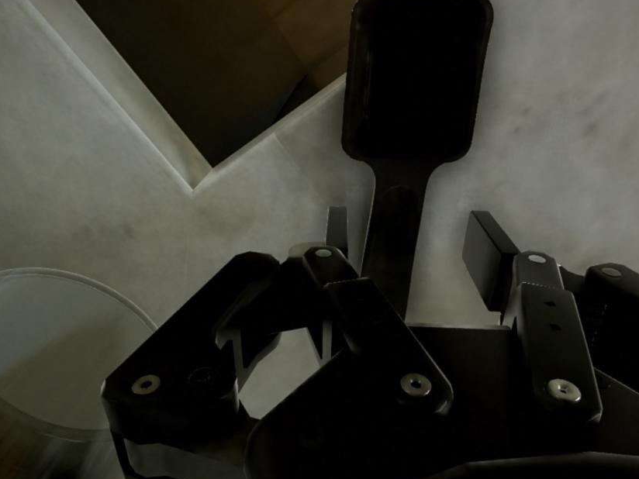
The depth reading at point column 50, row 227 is 8 inches.
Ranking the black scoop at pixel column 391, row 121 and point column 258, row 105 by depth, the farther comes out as point column 258, row 105.
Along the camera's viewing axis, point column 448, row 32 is 6 inches out.
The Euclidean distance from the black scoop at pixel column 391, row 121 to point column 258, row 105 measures 11 inches.
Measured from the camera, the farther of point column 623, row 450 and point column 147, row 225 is point column 147, row 225.
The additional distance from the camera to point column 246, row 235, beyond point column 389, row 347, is 4 inches.
